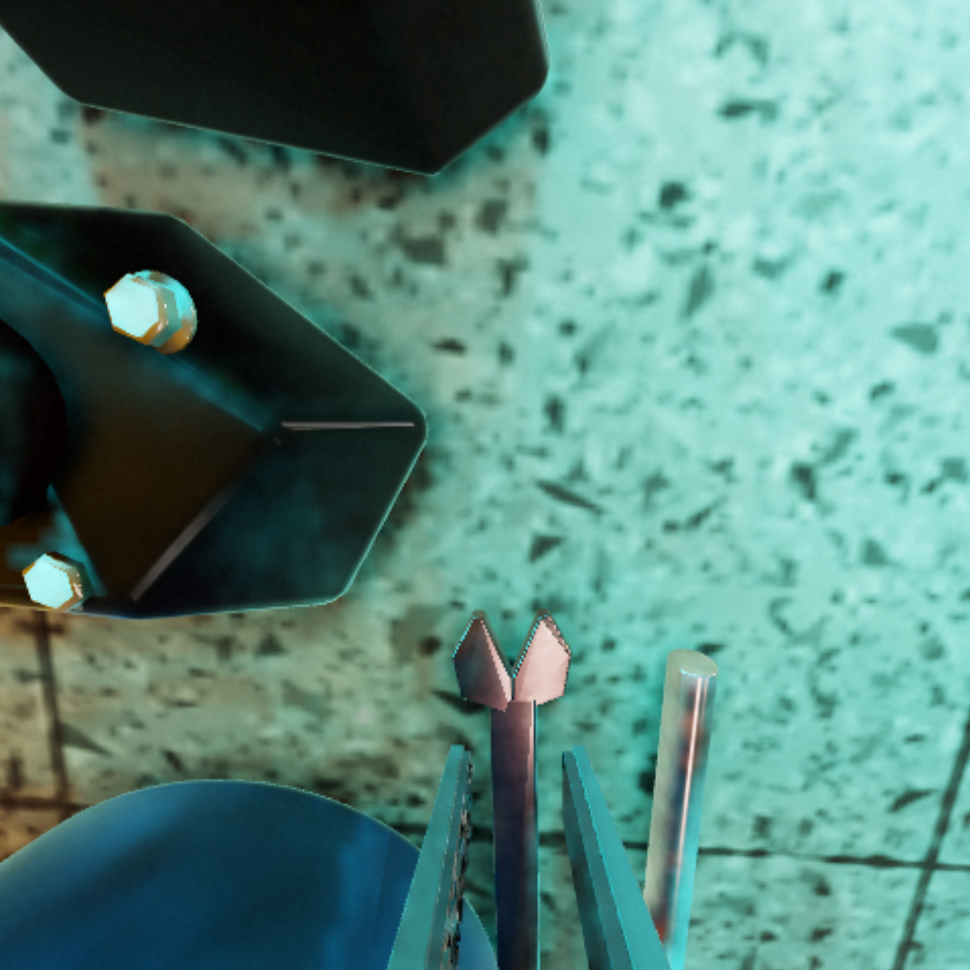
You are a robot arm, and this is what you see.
Question: How far forward is the big spanner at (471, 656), measured from the fingertips along where the gripper points? Round it.
Answer: 1 cm.

Question: distance left right from fingers to the axle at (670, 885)? Round it.
Answer: 5 cm right.

Question: Robot self-check: advance 3 cm in gripper direction; still short of the axle?
Answer: No.

Question: how far forward must the claw go to be level with point (902, 806)
Round it.
Answer: 3 cm.

Question: distance from fingertips to point (680, 656)? Round it.
Answer: 6 cm.

